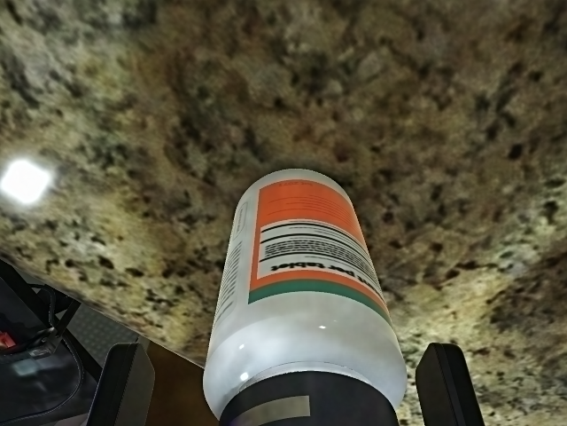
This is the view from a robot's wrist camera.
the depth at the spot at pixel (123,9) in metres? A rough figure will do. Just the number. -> 0.13
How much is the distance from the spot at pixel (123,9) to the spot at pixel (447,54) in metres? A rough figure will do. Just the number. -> 0.11
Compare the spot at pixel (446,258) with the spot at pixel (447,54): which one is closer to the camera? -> spot at pixel (447,54)
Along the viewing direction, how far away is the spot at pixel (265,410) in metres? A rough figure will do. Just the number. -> 0.07
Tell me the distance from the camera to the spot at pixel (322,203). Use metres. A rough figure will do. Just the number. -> 0.13
